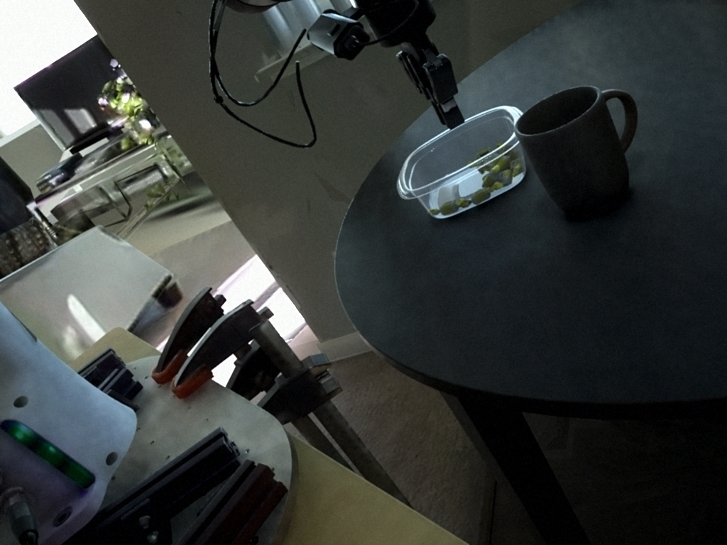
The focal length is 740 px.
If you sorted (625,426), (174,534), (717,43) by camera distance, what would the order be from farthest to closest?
(625,426), (717,43), (174,534)

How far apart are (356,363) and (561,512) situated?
131.1 cm

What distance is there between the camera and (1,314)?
51.6 cm

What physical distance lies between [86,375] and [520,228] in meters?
0.476

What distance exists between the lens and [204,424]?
58.8 cm

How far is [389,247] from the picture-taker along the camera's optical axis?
919 millimetres

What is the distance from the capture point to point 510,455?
84.3 cm

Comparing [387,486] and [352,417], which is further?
[352,417]

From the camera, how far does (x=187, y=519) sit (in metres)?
0.497

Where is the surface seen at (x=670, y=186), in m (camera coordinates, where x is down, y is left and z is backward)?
(-0.082, -0.295, -0.707)

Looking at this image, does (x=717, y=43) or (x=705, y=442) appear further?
(x=705, y=442)

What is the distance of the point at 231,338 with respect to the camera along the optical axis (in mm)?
656

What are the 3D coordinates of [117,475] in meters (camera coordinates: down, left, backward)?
(0.165, 0.199, -0.596)

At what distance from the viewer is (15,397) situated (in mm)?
495

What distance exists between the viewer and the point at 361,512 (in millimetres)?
432

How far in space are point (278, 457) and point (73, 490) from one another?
0.147 meters

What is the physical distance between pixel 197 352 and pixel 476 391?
0.800ft
